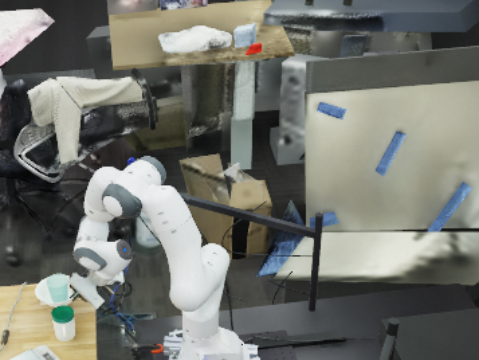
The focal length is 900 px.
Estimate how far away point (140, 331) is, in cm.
302.5
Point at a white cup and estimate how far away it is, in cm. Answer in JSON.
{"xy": [62, 321], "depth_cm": 294.9}
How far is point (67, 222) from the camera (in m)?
4.819
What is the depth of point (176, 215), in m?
2.468
